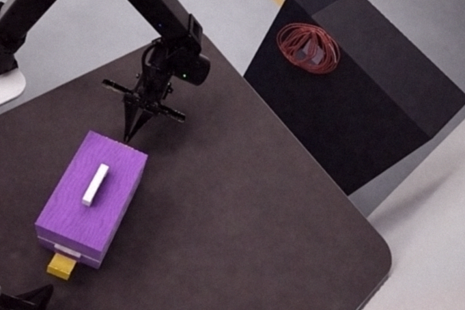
The lid: how wide (centimetres)? Digits only.
11.1
Measure longest side of the lid. [centimetres] Digits only.
19.4
How far does the lid lie from the point of view of this shot (centimetres)? Digits only.
72.8
